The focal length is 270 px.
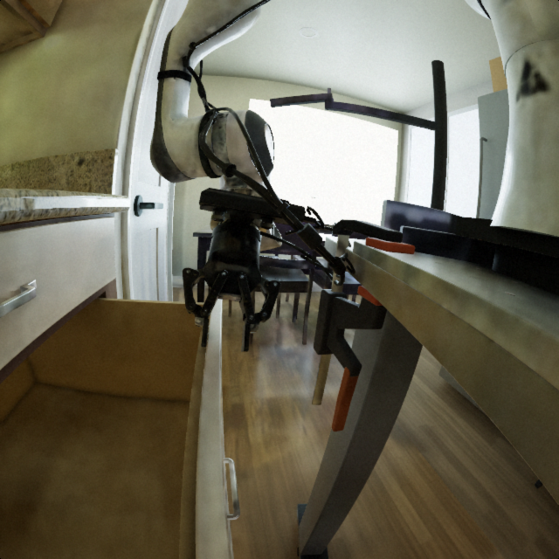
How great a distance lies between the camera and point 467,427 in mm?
1001

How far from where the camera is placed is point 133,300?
0.480 metres

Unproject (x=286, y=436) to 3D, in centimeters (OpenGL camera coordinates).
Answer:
(3.1, -66.3, -102.0)

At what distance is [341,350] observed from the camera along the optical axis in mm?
278

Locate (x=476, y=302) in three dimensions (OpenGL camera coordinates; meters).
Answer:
(0.074, -0.009, -0.083)

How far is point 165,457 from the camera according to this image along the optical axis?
1.267ft

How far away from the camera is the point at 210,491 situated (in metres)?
0.129

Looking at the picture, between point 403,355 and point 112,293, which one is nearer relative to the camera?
point 403,355

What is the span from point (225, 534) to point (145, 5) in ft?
2.956

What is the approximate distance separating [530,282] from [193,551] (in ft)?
0.880

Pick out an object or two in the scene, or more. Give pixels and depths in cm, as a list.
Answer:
- chair (289, 272): 199.5 cm

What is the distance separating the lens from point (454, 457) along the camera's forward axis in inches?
32.77

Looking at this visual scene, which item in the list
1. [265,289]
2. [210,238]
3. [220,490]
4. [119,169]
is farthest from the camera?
[210,238]

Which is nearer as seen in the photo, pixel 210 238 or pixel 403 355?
pixel 403 355

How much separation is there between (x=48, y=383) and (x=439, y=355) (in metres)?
0.783

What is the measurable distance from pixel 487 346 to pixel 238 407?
4.181ft

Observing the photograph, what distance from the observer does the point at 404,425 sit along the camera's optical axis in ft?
3.527

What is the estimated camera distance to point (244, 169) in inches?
13.79
